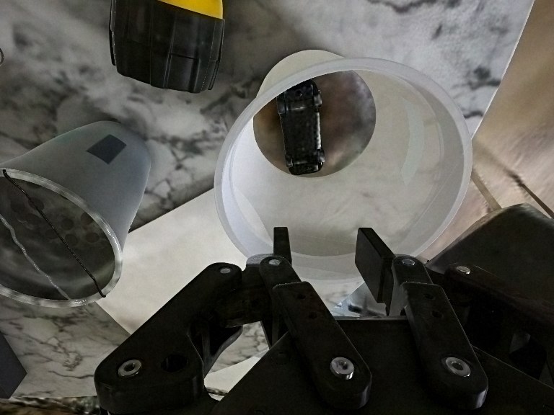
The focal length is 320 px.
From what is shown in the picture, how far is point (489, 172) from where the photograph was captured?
1.13 m

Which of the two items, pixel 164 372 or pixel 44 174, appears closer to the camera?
pixel 164 372

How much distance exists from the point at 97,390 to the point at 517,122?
4.240ft

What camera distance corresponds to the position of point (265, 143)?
244mm

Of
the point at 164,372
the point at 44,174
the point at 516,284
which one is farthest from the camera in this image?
the point at 516,284

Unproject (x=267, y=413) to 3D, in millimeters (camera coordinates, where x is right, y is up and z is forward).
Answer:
(-2, -42, 66)

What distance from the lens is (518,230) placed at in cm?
64.8

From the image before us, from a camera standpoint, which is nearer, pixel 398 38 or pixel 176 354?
pixel 176 354

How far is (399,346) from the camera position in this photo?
0.279ft

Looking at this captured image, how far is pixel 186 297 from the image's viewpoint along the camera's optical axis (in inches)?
3.94

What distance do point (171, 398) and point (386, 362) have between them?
5.1 cm

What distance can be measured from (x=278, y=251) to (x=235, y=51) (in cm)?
17.1

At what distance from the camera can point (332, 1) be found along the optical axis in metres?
0.22

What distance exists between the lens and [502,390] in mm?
72

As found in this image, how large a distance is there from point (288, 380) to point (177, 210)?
0.26 metres

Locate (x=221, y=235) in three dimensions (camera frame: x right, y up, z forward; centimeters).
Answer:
(-5.7, -2.9, 33.1)

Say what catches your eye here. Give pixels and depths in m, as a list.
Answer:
- cylindrical container [54, 226]: 0.174 m

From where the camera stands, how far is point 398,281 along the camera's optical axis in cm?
11.2
